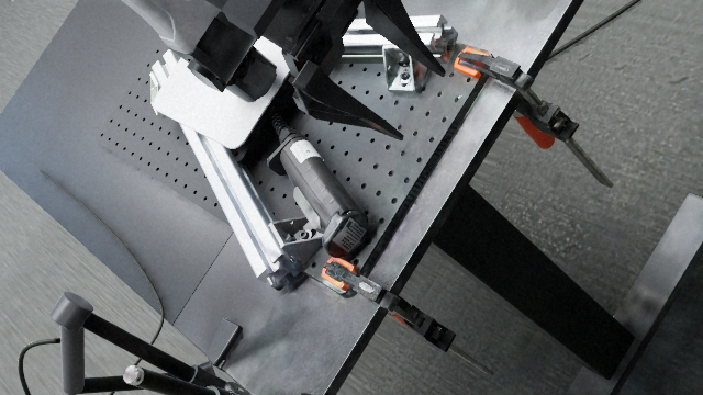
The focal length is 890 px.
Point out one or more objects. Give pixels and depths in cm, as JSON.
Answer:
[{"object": "grey cylinder", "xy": [334, 211], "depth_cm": 92.1}]

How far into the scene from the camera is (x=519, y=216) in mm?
1788

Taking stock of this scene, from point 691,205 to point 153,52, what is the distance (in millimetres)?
910

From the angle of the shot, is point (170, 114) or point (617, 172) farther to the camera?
point (617, 172)

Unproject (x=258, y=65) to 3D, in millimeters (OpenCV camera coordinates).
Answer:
(-110, -157, 1057)

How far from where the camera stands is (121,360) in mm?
2319

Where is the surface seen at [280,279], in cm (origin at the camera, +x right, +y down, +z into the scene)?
(-7.7, 8.9, 96.5)

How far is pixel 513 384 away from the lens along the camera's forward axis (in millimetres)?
1629

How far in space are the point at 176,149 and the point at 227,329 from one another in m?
0.319

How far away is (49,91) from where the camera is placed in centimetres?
153.6

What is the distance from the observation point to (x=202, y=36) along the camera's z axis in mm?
998

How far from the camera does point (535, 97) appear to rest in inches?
36.02

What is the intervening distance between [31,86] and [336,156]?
0.808 metres

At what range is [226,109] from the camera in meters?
1.110

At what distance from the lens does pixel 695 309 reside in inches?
58.79

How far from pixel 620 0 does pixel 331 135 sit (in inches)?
42.77

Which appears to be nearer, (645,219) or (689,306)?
(689,306)

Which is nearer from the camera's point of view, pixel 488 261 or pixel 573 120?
pixel 488 261
